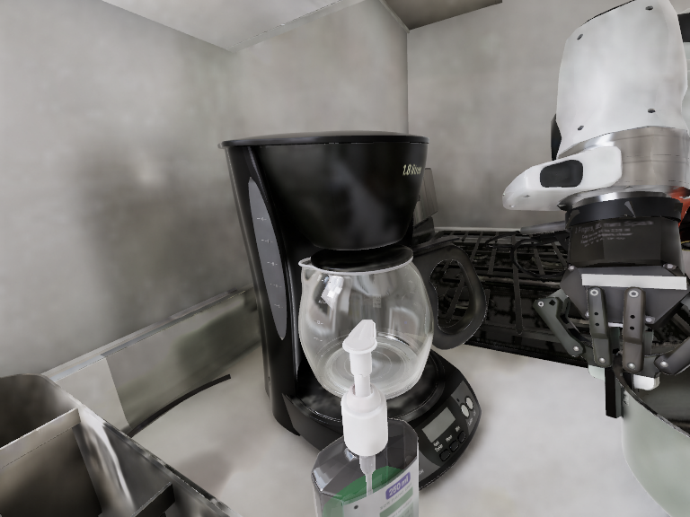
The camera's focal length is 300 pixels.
<question>By what amount is the stove grate seen at (550, 337) deeper than the spot at pixel (200, 495)? [inches] Digits only.</question>
<answer>11.8</answer>
<question>What's the distance to the spot at pixel (467, 181) from the camera position? [inches] Digits only.</question>
<answer>46.2</answer>
<question>Say the depth of the spot at pixel (330, 239). [inches] Digits only.</question>
<answer>10.5</answer>
